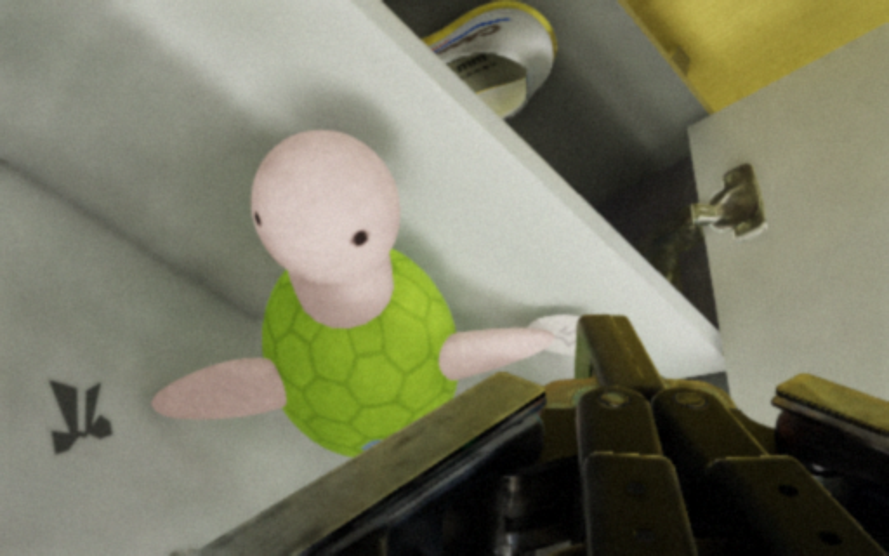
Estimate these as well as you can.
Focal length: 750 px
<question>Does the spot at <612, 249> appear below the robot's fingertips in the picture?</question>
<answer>No.</answer>
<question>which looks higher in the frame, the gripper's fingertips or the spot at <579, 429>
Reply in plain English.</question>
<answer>In the frame, the gripper's fingertips appear higher than the spot at <579, 429>.</answer>
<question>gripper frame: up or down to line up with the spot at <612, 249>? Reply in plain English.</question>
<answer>You'd move down.</answer>
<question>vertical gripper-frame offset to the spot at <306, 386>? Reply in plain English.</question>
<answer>Move 11.2 centimeters down.</answer>
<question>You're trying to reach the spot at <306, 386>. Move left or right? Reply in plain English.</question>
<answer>Hmm, left.</answer>
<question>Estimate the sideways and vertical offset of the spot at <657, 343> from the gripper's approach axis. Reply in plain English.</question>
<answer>Shift 8.8 centimeters right and 11.6 centimeters down.</answer>
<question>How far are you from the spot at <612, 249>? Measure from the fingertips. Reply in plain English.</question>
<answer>22.7 centimeters, roughly.</answer>
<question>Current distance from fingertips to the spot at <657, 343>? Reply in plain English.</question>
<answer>Estimated at 29.6 centimeters.</answer>
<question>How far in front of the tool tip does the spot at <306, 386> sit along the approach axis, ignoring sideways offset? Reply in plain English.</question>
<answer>Around 19.3 centimeters to go.</answer>
